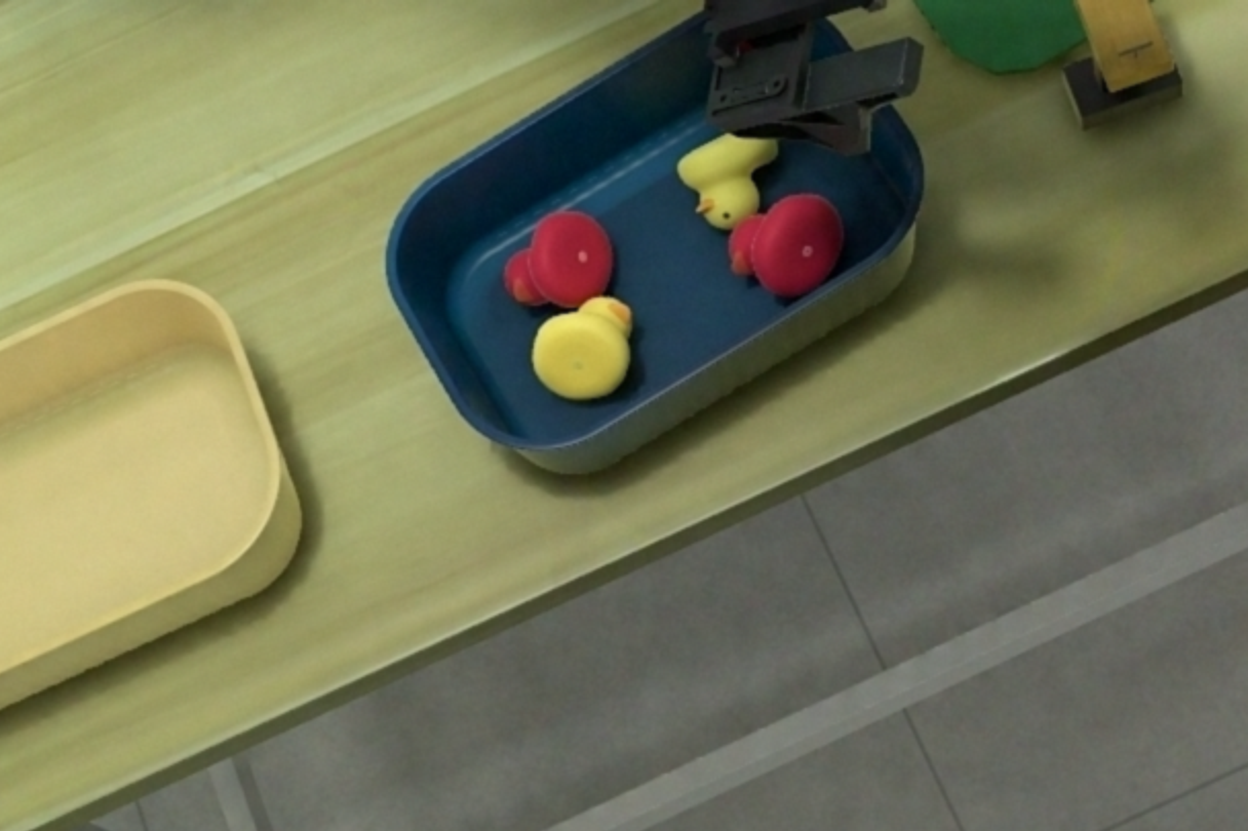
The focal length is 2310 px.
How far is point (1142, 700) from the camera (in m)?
1.762
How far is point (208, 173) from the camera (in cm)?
118.9
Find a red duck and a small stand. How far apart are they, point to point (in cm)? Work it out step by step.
Red duck: pixel (797, 251), depth ≈ 107.2 cm
Small stand: pixel (1132, 66), depth ≈ 103.4 cm
Difference in the image plane ≈ 16.7 cm
Depth difference = 107.2 - 103.4 = 3.8 cm
Distance = sqrt(difference in the image plane^2 + depth difference^2) = sqrt(16.7^2 + 3.8^2) = 17.1 cm
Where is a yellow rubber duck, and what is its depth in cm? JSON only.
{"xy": [711, 171], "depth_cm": 108.6}
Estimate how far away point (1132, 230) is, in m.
1.079
